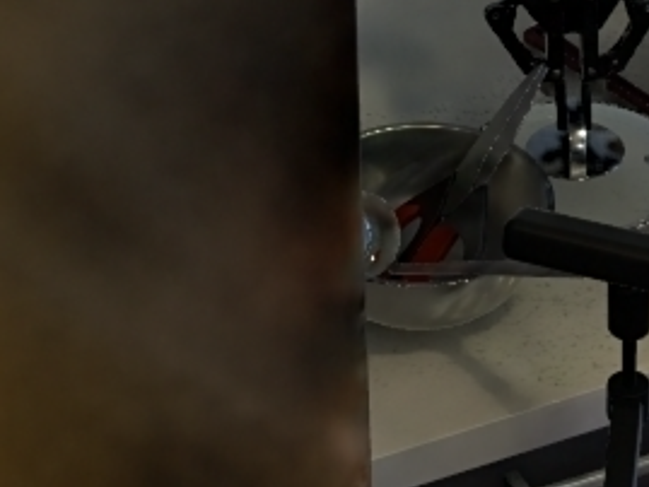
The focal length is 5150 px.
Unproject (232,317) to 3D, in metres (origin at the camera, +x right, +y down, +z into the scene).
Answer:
(-0.057, 0.046, 3.203)

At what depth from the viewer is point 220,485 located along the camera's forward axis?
10.760 ft

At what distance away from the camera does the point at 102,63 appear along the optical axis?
9.942ft

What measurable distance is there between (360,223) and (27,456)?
25.6cm

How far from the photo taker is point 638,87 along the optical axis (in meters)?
3.981

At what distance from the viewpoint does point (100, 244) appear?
3109mm

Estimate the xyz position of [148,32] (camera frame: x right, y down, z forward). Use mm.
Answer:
(-104, -125, 3036)

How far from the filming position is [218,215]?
10.331ft

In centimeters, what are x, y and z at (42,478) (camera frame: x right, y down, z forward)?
(-17.5, 14.6, 319.3)

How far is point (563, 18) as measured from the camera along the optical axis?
12.625ft

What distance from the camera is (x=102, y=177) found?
10.104 feet

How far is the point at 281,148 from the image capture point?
10.327 ft

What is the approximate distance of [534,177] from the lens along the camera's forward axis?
379.5cm
